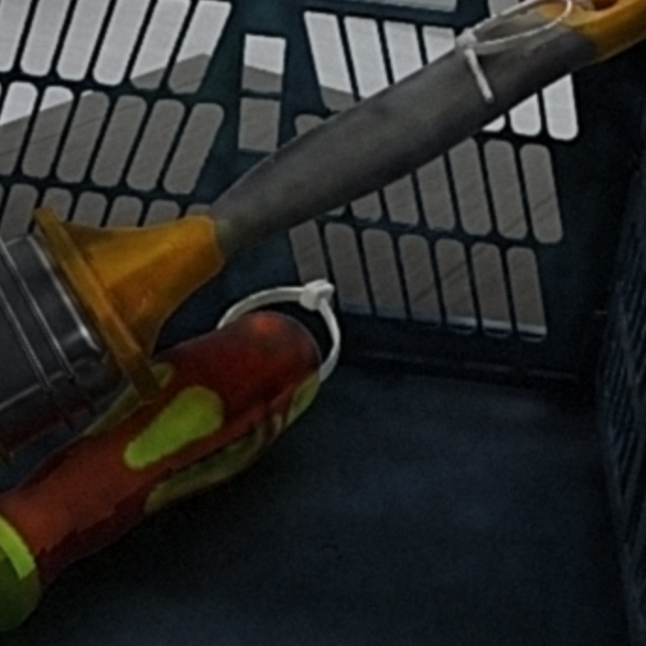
### What distance separates the spot at [357, 573] from the spot at [335, 562]? (Unit: m) Number only.
0.006

### For the log: distance between the spot at [468, 310] and the spot at [316, 425]? (Unit: m) Number only.
0.083

### Give me the depth of the spot at [468, 310]. (Unit: m) Number only.
0.386

